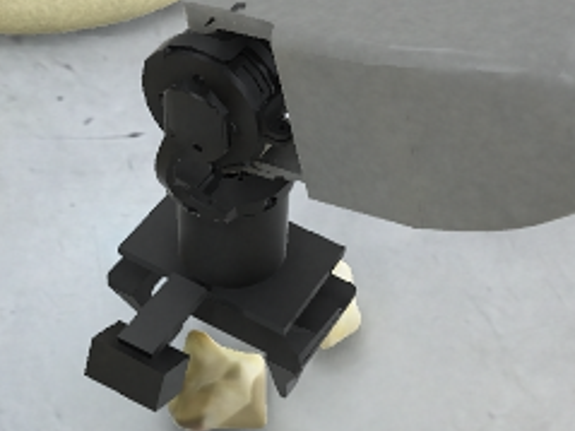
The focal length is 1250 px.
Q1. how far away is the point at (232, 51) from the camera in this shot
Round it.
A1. 21 inches

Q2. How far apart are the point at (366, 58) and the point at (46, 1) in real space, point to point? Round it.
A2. 22 inches

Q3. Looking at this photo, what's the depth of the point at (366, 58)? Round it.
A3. 19 inches

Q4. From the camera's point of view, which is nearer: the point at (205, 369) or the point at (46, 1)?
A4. the point at (205, 369)

